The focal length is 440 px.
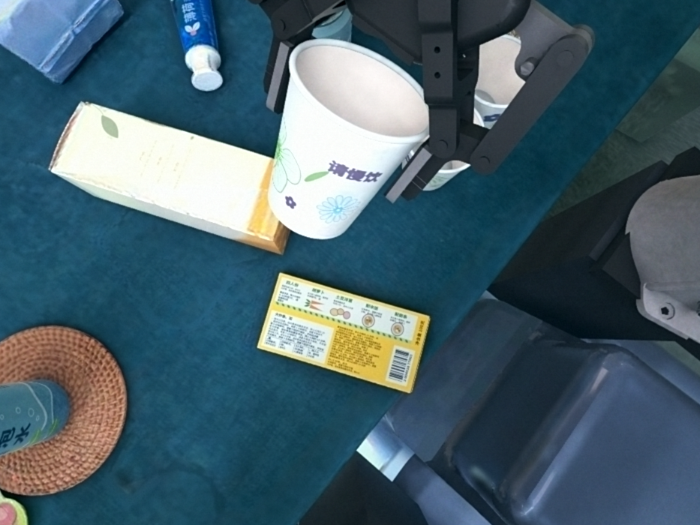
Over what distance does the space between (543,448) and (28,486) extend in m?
0.481

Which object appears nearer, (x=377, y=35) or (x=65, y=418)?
(x=377, y=35)

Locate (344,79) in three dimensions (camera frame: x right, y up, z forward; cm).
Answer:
(-0.3, 9.8, 23.6)

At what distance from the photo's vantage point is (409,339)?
426mm

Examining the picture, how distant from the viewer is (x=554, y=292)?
0.606 meters

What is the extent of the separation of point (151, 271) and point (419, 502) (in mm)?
601

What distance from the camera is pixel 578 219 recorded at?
1.958 feet

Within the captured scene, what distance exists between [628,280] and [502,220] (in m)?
0.134

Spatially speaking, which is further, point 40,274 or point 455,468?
point 455,468

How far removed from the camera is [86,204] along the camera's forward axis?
456 mm

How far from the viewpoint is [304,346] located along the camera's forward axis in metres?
0.422

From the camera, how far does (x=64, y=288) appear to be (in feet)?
1.449

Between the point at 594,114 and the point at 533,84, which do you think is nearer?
the point at 533,84

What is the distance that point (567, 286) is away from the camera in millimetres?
563

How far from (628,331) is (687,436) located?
15.8 centimetres

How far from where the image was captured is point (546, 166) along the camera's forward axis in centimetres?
48.2

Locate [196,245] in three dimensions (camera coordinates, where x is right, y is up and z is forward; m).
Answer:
(-0.158, 0.018, 0.454)
